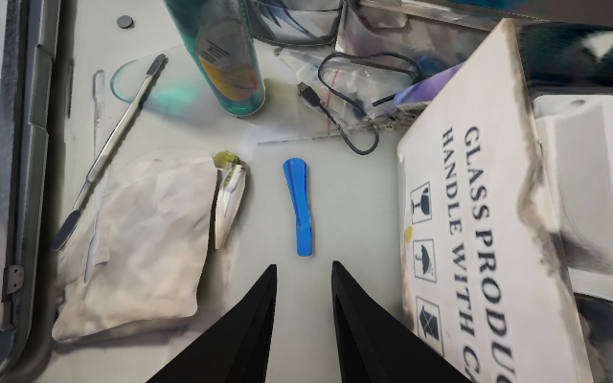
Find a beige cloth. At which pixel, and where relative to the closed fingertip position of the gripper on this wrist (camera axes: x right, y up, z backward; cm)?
(157, 258), offset (-9.2, -0.1, -2.6)

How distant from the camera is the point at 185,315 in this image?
0.122 meters

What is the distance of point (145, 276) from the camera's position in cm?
13.2

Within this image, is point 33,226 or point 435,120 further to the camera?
point 33,226

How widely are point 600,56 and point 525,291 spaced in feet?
0.340

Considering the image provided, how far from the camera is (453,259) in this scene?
9.5cm

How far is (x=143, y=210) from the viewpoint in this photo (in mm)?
150

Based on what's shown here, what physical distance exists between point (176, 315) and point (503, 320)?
150mm

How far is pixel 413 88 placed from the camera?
0.148 metres

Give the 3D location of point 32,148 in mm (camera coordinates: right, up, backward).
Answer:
(-191, 30, -150)

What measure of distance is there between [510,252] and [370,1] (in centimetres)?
16.1

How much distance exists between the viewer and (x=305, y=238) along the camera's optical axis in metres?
0.149

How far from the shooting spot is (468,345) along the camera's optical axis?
0.083 metres

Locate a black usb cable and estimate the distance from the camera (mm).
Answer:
(308, 97), 175 mm

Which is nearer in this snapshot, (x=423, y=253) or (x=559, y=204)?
(x=559, y=204)

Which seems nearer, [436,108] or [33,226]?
[436,108]

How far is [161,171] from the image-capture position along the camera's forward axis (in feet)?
0.518

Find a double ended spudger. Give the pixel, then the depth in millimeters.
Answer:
[102,155], 161 millimeters

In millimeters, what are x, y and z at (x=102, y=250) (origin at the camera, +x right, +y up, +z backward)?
(-134, -39, -143)

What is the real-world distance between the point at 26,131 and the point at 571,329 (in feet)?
0.950
